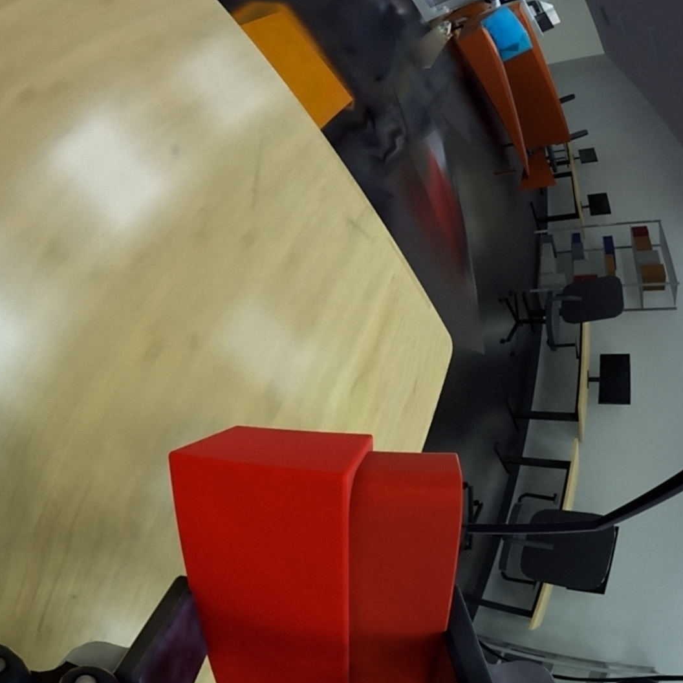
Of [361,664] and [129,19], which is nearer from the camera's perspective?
[361,664]

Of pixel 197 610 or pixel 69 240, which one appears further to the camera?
pixel 69 240

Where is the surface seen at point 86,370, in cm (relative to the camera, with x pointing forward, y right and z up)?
(14.7, -12.1, -1.3)

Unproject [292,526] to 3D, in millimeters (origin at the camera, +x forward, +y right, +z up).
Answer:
(63, -9, -34)

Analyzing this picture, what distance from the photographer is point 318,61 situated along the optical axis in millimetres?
1396

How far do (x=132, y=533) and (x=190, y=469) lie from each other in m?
0.139

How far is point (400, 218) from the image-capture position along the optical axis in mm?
1842

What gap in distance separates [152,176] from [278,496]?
0.607 feet

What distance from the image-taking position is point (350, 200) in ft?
0.980

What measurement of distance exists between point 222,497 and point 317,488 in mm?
20

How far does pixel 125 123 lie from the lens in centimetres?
15.5

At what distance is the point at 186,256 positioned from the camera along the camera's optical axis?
19.0 cm

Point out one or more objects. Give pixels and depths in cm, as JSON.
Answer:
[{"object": "red building block", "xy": [363, 610], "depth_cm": 6.1}]

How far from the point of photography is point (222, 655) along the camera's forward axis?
0.068 m

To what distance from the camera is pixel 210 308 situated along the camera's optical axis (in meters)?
0.201

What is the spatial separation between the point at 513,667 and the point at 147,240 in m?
0.217

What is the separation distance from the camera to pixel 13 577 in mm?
101

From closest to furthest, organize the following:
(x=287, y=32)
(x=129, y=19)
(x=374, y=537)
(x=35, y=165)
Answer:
(x=374, y=537)
(x=35, y=165)
(x=129, y=19)
(x=287, y=32)
